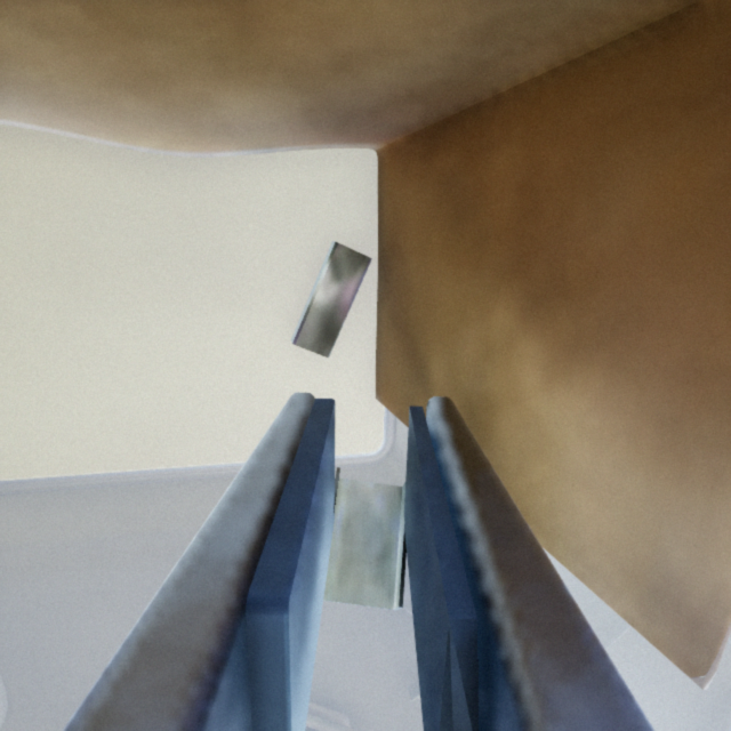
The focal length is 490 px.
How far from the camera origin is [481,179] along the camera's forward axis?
0.097m

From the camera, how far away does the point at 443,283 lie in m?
0.116

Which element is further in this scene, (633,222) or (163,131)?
(163,131)

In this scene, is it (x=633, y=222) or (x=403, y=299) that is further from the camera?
(x=403, y=299)

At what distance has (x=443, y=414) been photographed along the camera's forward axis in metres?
0.068

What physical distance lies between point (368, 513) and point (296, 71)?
7.0 centimetres

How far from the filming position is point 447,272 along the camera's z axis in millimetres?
114

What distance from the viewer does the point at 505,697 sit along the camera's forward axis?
0.030 meters

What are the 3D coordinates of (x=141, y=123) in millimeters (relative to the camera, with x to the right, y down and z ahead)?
(-47, -50, 102)

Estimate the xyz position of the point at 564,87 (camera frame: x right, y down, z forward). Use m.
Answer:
(0.030, -0.042, 0.074)

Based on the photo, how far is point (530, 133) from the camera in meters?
0.081

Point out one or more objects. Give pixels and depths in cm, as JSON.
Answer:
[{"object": "metal strip", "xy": [339, 291], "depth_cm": 15.1}]

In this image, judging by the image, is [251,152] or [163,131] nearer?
[163,131]

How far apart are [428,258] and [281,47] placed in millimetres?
67

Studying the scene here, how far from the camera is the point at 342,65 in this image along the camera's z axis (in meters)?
0.070

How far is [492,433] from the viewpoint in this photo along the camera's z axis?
0.330ft

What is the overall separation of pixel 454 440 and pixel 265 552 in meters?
0.028

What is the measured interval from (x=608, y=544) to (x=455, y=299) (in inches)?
2.31
